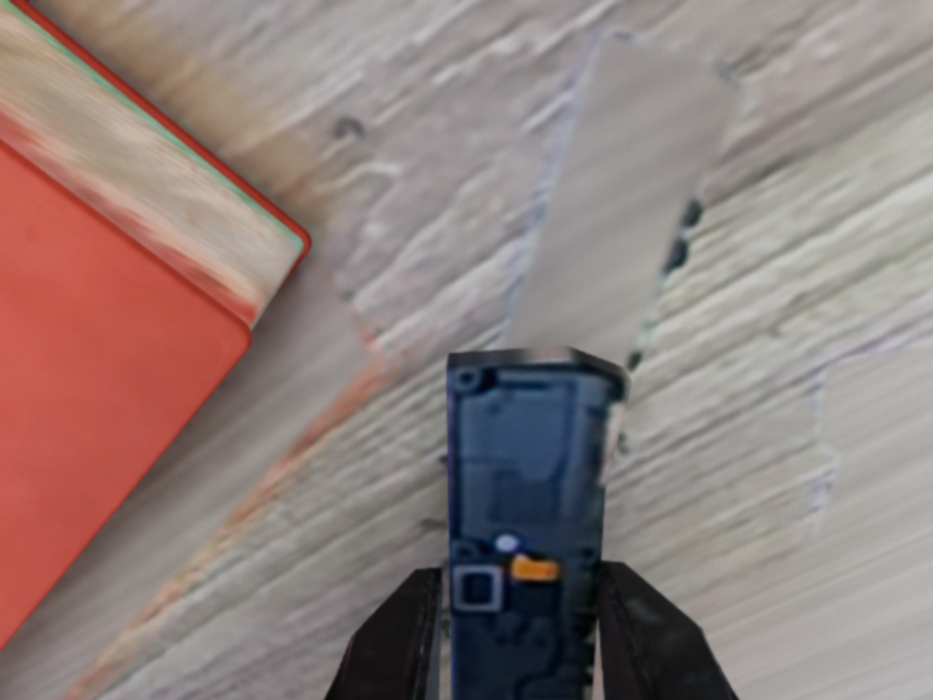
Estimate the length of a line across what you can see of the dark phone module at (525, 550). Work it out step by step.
True span ≈ 1.9 cm
Edge pixels: (449, 550), (601, 550)
Span in pixels = 601 - 449 = 152 px
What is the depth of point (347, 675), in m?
0.078
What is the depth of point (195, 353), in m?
0.089
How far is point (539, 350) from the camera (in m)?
0.089
